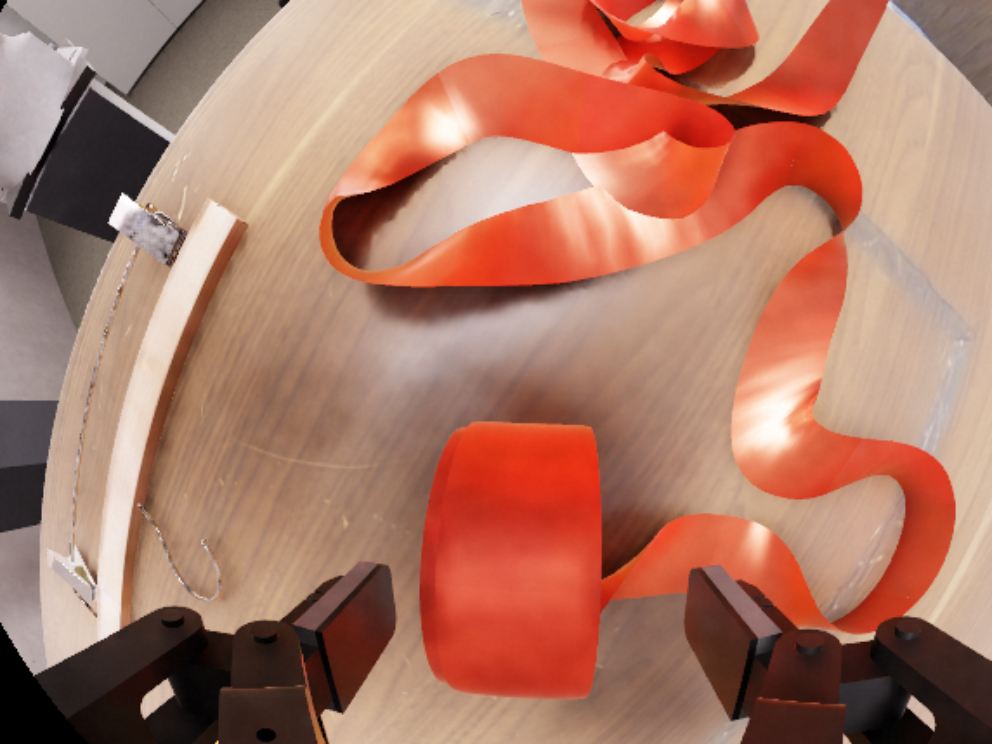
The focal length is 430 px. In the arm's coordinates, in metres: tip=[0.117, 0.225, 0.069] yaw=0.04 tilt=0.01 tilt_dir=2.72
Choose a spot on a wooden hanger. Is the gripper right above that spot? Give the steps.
Wooden hanger: at (132, 219)
Spot straight below the gripper: (544, 520)
Gap right in the image ~ -0.216 m
Gap up in the image ~ 0.130 m
Image right, in the arm's axes = (cos(yaw), sin(yaw)) = (cos(0.04), sin(0.04)) = (0.999, 0.040)
Image up, in the arm's axes = (-sin(yaw), cos(yaw)) = (-0.040, 0.999)
Move = gap right * image right + gap up * image up = -0.216 * (0.999, 0.040) + 0.130 * (-0.040, 0.999) = (-0.221, 0.121) m
Target = tip + move = (0.117, 0.225) + (-0.221, 0.121) = (-0.104, 0.346) m
Distance to move = sqrt((-0.221)**2 + 0.121**2) = 0.252 m
Lined up (within 0.02 m)? 0.252 >= 0.02, so no
